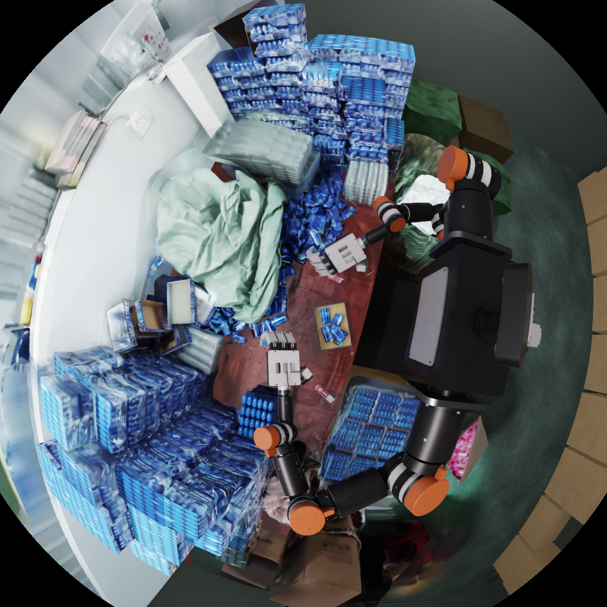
[request] how far is it the spot at x=431, y=354 to the pale green cloth at x=192, y=207
In cm, please. Tell me briefly.
[reply] roughly 81.8 centimeters
[request] Which is farther away in this picture, the pale green cloth at x=192, y=207 or the spot at x=431, y=354? Tell me briefly.
[reply] The pale green cloth at x=192, y=207.
[request] I'd like to know how much farther the spot at x=401, y=254 is than the spot at x=207, y=197 from where the camera is. In cm, please. Tell me briefly.
[reply] 70.9 centimeters more distance.
[request] What depth does the camera see the spot at x=207, y=427 at (cm)? Answer in a sentence.
[reply] I'd estimate 77.8 centimeters.
